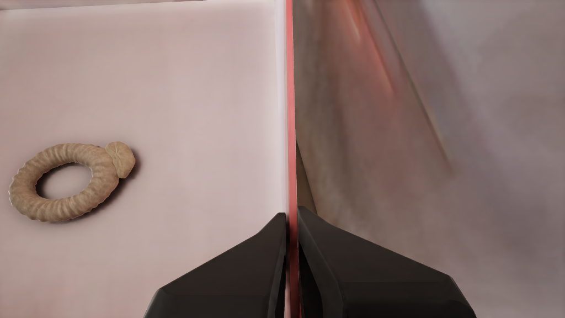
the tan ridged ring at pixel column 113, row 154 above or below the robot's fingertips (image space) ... above
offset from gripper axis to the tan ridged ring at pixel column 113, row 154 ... left: 12.1 cm, down: 1.4 cm
